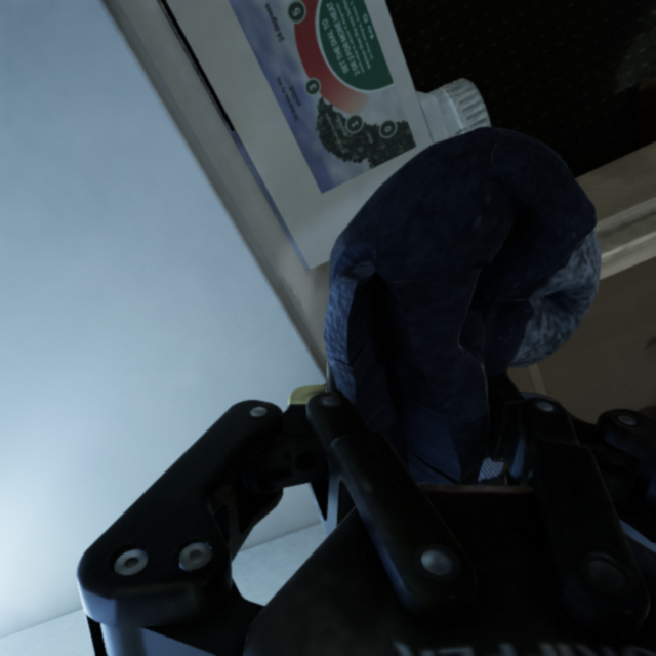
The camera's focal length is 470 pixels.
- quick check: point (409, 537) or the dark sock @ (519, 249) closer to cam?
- Point (409, 537)
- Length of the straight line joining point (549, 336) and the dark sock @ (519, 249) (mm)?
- 41 mm
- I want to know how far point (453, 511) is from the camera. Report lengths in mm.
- 89 mm
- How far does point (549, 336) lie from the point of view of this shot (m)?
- 0.150 m
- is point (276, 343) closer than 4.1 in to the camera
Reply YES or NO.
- NO
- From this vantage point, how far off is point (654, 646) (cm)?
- 6.6 cm
